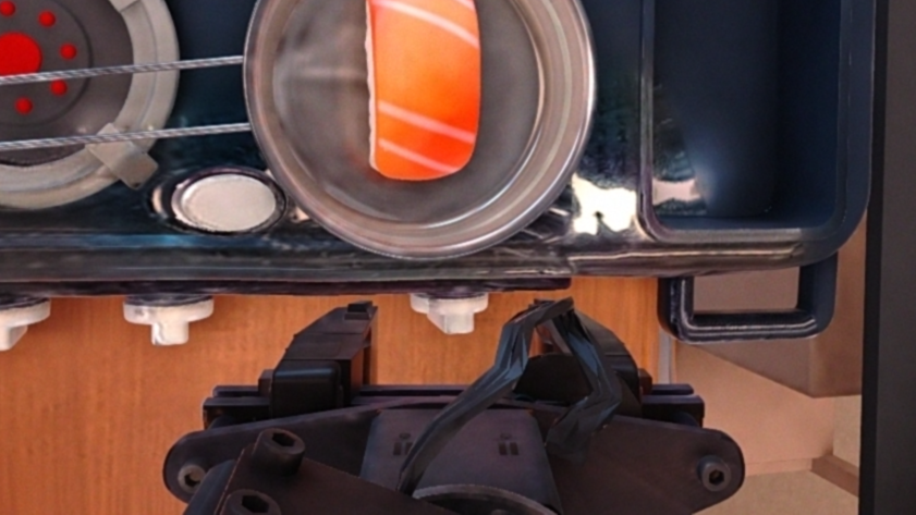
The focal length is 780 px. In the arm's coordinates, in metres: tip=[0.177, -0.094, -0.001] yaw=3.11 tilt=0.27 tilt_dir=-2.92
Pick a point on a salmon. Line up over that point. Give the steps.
Salmon: at (439, 138)
Going straight down, the gripper lands at: (390, 292)
Gap right in the image ~ -0.001 m
Gap up in the image ~ 0.054 m
Image right, in the arm's axes = (cos(yaw), sin(yaw)) = (cos(3.11), sin(3.11)) = (-1.000, 0.032)
Image up, in the arm's axes = (-sin(yaw), cos(yaw)) = (-0.032, -1.000)
Move = gap right * image right + gap up * image up = -0.001 * (-1.000, 0.032) + 0.054 * (-0.032, -1.000) = (-0.001, -0.054) m
Target = tip + move = (0.177, -0.094) + (-0.001, -0.054) = (0.176, -0.148) m
Distance to move = sqrt((-0.001)**2 + (-0.054)**2) = 0.054 m
Lined up before the move (within 0.02 m)? 0.054 >= 0.02, so no
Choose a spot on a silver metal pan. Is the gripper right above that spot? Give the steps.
Silver metal pan: at (291, 56)
Going straight down, the gripper lands at: (390, 292)
Gap right in the image ~ -0.037 m
Gap up in the image ~ 0.078 m
Image right, in the arm's axes = (cos(yaw), sin(yaw)) = (cos(3.11), sin(3.11)) = (-1.000, 0.032)
Image up, in the arm's axes = (-sin(yaw), cos(yaw)) = (-0.032, -1.000)
Move = gap right * image right + gap up * image up = -0.037 * (-1.000, 0.032) + 0.078 * (-0.032, -1.000) = (0.035, -0.079) m
Target = tip + move = (0.177, -0.094) + (0.035, -0.079) = (0.212, -0.173) m
Distance to move = sqrt(0.035**2 + (-0.079)**2) = 0.086 m
Lined up (within 0.02 m)? 0.086 >= 0.02, so no
